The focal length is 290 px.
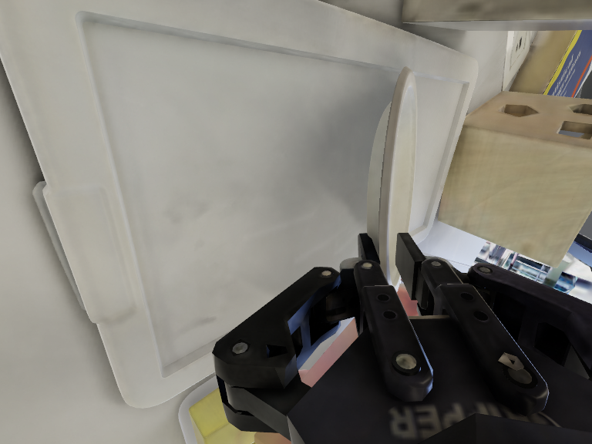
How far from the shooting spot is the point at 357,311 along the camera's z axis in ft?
0.403

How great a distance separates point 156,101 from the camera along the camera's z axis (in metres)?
0.113

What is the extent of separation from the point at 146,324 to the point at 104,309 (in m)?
0.020

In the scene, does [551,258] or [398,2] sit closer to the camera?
[398,2]

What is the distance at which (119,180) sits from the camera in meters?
0.116

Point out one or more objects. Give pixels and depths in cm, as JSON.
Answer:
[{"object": "wooden shape sorter cube", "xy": [525, 179], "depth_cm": 26.9}]

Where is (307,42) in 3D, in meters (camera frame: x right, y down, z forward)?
(0.006, -0.085, 0.136)

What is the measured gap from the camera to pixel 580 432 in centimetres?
3.6

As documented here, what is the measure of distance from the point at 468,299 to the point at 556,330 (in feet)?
0.145

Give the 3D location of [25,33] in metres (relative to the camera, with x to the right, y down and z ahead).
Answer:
(-0.070, -0.050, 0.084)

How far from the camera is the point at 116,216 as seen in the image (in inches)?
4.55

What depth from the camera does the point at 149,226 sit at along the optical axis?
13.0 centimetres

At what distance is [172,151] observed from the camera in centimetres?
12.3

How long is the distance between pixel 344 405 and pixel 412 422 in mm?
16

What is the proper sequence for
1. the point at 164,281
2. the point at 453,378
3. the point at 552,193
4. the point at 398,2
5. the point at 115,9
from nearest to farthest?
the point at 453,378
the point at 115,9
the point at 164,281
the point at 398,2
the point at 552,193

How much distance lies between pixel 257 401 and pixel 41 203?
0.318 ft

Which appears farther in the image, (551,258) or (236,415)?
(551,258)

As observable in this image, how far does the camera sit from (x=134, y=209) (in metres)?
0.123
